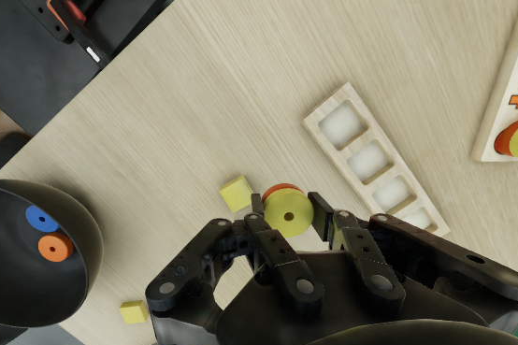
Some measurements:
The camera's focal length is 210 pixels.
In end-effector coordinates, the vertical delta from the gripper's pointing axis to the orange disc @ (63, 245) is 8.7 centimeters down.
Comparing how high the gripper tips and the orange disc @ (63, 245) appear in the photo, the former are higher.
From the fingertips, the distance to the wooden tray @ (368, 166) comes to 13.2 centimeters.
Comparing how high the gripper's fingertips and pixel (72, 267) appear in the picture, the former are higher.
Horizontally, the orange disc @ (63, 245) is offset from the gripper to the left.
